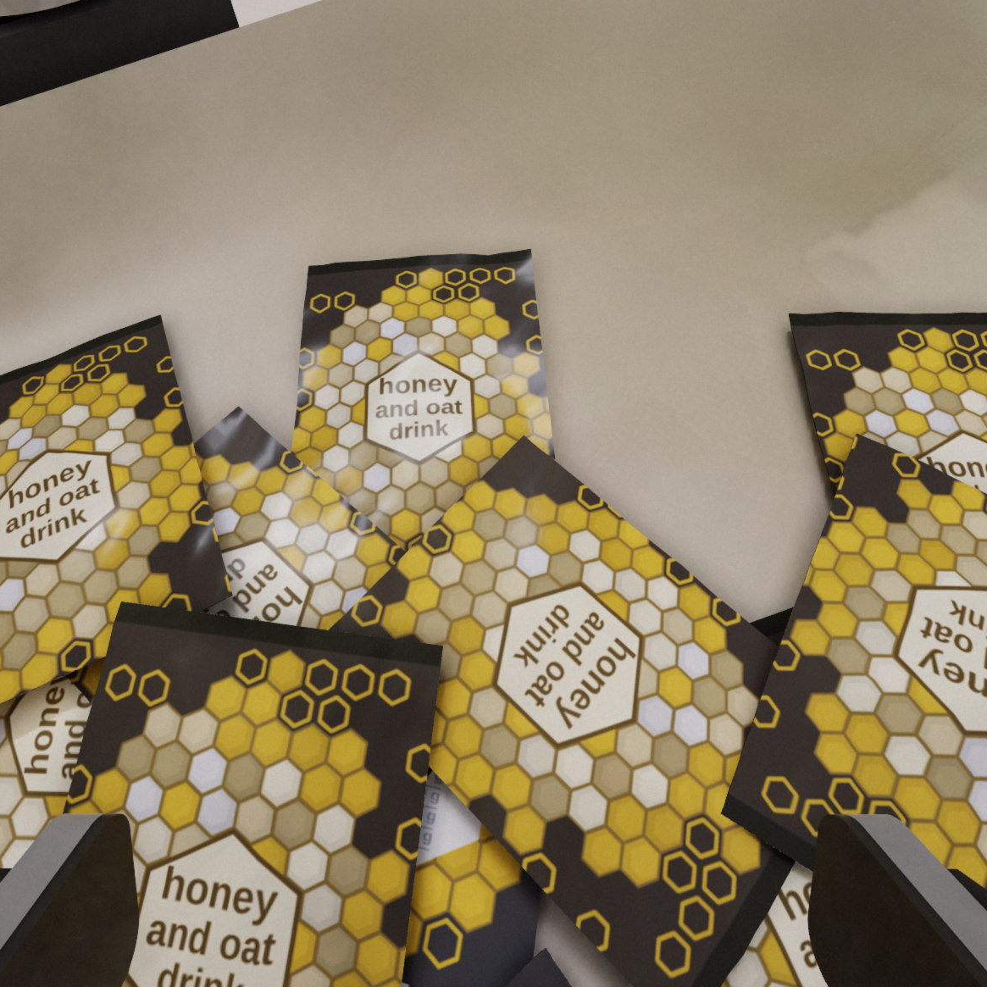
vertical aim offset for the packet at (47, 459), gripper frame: Up 0.033 m
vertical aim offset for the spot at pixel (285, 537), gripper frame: Up 0.015 m
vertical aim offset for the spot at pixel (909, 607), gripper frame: Up 0.004 m
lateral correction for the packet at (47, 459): Left
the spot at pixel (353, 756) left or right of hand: Left
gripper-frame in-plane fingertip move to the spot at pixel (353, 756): Left 0.023 m, down 0.021 m
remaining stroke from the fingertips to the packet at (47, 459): 0.091 m
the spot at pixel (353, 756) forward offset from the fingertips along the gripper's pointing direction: 0.043 m
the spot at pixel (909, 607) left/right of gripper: Right
